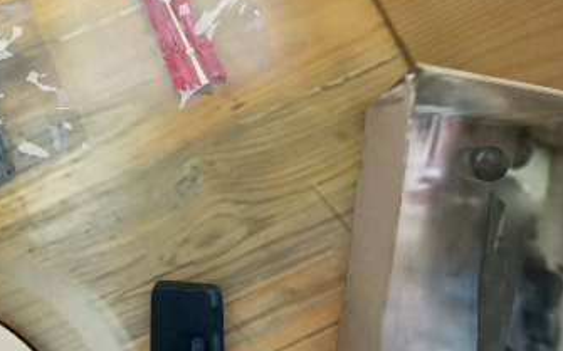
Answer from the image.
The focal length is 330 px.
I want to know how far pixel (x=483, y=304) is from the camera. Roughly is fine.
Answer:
0.24 m
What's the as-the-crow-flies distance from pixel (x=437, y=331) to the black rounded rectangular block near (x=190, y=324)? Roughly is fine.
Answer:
0.16 m
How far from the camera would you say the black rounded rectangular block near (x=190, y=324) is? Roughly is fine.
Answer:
0.20 m
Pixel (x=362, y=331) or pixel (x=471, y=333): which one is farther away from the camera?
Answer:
Pixel (x=471, y=333)
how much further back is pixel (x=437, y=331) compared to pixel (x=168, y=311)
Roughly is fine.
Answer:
0.06 m
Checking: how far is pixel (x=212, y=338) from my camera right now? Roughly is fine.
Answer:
0.20 m
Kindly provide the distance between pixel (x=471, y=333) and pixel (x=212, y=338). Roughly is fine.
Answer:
0.17 m
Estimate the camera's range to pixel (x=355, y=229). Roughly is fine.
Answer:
0.23 m
